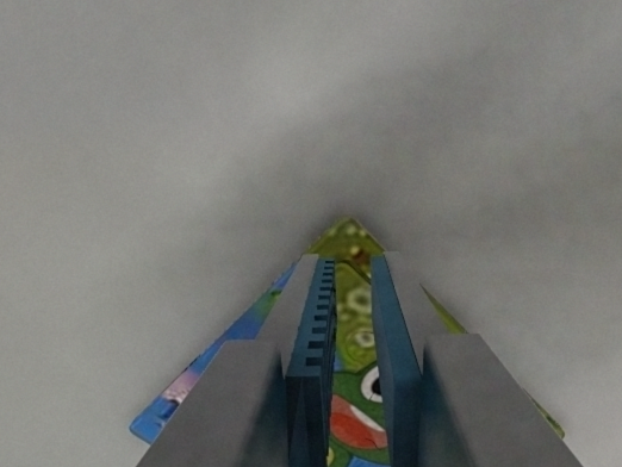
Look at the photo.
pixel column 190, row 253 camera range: 152 millimetres
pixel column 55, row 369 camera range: 174 millimetres
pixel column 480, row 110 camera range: 128 millimetres
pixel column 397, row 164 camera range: 135 millimetres
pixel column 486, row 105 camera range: 127 millimetres
